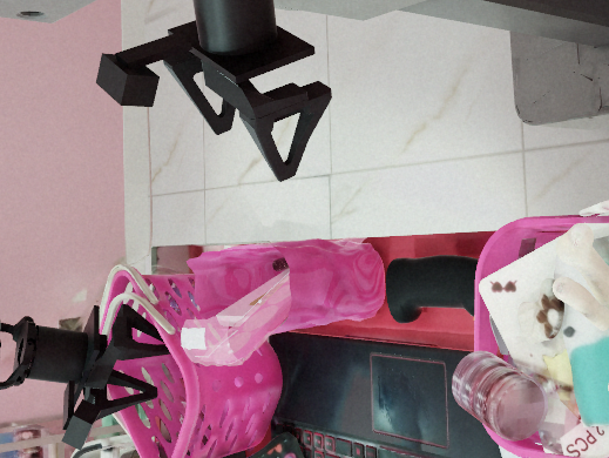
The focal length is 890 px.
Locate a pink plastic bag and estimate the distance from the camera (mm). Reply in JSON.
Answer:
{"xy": [337, 293], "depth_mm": 877}

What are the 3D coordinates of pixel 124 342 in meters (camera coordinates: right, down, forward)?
(-0.192, 0.119, 0.978)

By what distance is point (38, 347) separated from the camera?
0.972 metres

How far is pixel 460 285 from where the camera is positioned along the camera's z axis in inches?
31.08

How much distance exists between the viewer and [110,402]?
40.97 inches

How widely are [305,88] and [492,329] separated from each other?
0.215m

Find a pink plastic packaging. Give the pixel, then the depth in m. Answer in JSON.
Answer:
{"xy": [236, 345], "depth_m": 0.833}

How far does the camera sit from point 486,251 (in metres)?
0.654

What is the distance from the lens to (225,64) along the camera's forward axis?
2.006 feet

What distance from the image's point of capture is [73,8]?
36.56 inches

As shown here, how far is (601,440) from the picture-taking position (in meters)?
0.572

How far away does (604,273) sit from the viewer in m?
0.526

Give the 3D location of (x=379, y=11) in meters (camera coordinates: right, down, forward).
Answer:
(0.105, -0.303, 1.215)
